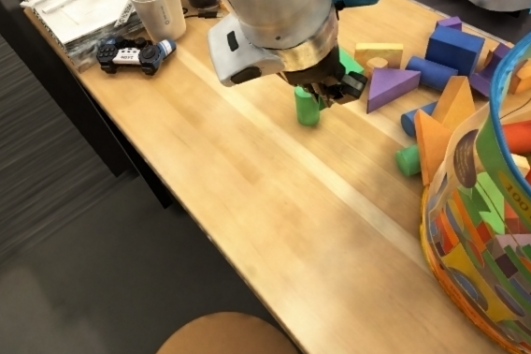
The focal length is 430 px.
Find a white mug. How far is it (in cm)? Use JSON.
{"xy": [163, 1], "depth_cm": 81.1}
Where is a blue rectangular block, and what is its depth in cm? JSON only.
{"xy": [442, 50], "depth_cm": 68.7}
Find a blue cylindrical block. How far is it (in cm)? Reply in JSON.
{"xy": [433, 69], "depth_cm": 69.4}
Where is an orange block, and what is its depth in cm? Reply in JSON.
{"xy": [426, 137], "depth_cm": 57.5}
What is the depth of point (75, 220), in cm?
190.9
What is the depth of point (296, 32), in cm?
36.1
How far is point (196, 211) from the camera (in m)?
0.650
